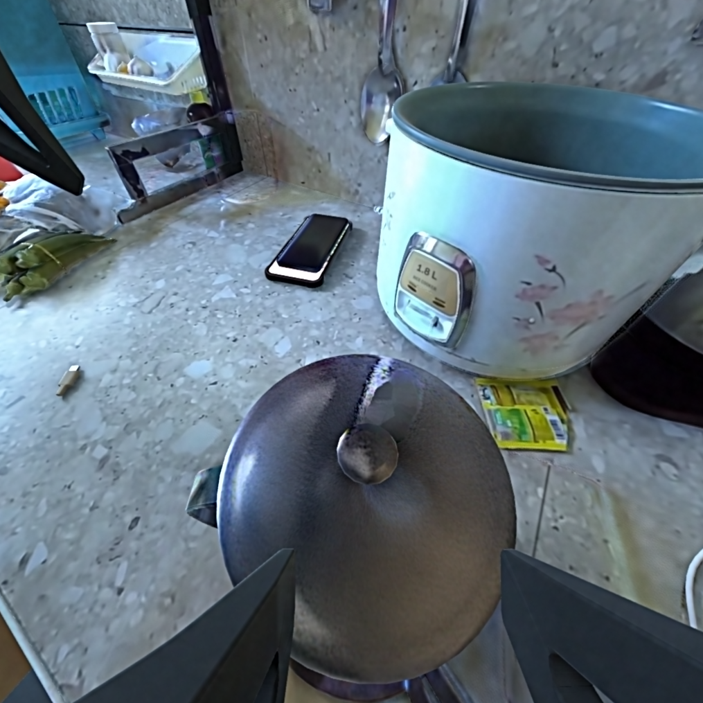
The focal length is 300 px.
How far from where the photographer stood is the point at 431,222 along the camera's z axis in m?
0.21

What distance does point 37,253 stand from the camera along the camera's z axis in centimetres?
36.9

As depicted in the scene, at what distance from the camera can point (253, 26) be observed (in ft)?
1.39

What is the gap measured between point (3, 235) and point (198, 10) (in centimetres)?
43.7

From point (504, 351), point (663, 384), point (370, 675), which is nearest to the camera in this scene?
point (370, 675)

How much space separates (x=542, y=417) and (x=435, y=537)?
0.22 meters

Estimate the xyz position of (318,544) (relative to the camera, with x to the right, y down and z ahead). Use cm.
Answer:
(-1.1, 6.7, 11.5)

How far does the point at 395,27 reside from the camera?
34.1 cm

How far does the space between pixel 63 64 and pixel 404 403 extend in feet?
3.50

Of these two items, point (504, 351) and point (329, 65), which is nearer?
point (504, 351)

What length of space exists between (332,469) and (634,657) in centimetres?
10.0

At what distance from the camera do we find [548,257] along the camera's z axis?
0.19 metres

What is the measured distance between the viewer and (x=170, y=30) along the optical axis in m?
0.48

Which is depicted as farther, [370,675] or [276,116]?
[276,116]

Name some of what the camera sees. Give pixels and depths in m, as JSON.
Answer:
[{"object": "white rice cooker pot", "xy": [462, 244], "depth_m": 0.207}]

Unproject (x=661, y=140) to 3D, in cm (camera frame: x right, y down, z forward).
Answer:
(26.9, -18.5, 25.0)

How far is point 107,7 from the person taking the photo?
53.2 cm

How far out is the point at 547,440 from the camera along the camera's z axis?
27.2 cm
